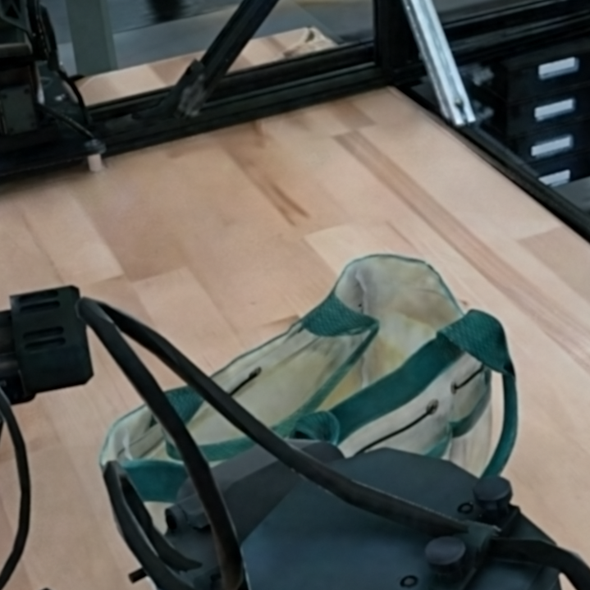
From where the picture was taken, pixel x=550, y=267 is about 915 mm away.
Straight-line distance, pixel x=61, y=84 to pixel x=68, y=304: 540 mm.
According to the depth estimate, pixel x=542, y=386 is 800 mm from the camera.
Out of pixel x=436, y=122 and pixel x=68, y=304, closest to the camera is pixel x=68, y=304.
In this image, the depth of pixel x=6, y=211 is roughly 1037 mm.
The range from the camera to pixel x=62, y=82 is 1187 mm.
